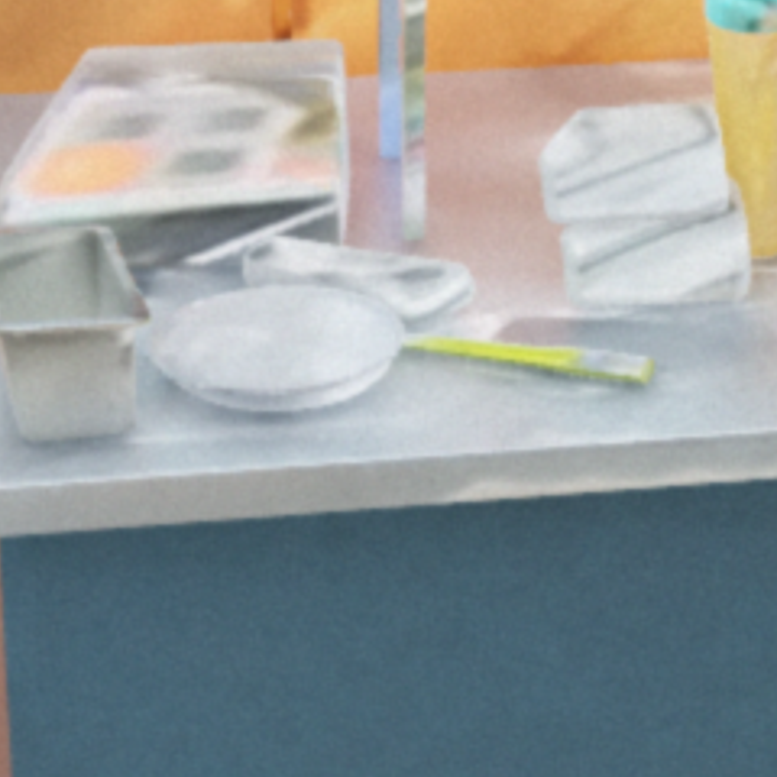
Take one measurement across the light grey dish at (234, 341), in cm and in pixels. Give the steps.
Physical span ≈ 18.7 cm
Edge pixels: (145, 348), (401, 348)
Apparent span = 401 − 145 = 256 px
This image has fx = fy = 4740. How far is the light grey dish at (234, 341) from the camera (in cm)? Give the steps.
Depth = focal length × physical span / apparent span = 4740 × 18.7 / 256 = 346.2 cm
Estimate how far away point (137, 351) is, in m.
3.537
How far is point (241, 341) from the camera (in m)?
3.552
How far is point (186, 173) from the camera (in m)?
3.640
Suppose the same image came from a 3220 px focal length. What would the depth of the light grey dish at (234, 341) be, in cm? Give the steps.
Depth = focal length × physical span / apparent span = 3220 × 18.7 / 256 = 235.2 cm
